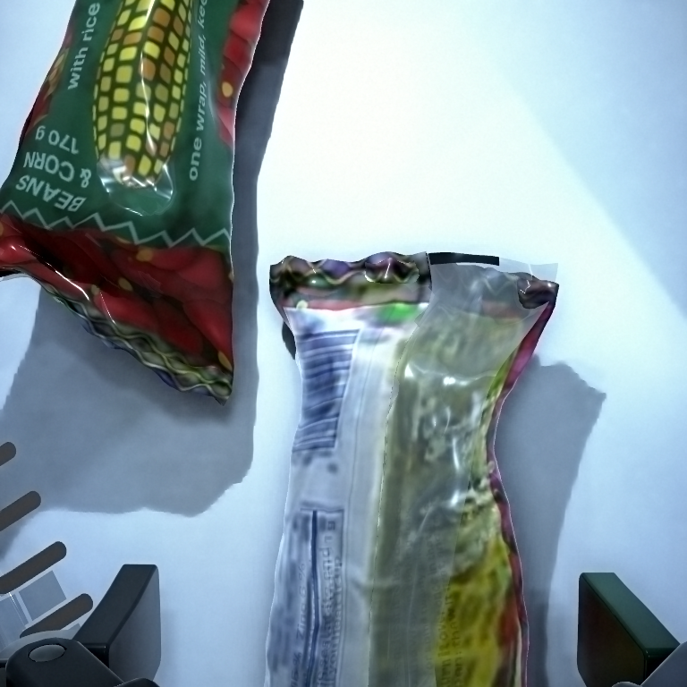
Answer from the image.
(1) from the fingertips, is the red green food packet at pixel (153,259) under 1.5 inches away
Answer in JSON.
Solution: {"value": false}
(2) What lateral offset do the fingertips have to make up to be aligned with pixel (243,672)? Measure in inches. Answer in JSON. Count right as positive.
Solution: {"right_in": -1.2}
(3) Say the move that gets the fingers lined up with pixel (564,521). Measure in inches. Answer in JSON. Count right and up as positive.
Solution: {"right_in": 1.9, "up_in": 0.3}
(4) Please say distance from gripper finger tip until pixel (625,540). Measure in inches. Answer in JSON.
Solution: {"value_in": 2.5}
(5) Along the gripper's axis, how far is pixel (564,521) ahead of the jaws? Measure in inches. Answer in JSON.
Solution: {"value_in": 0.8}
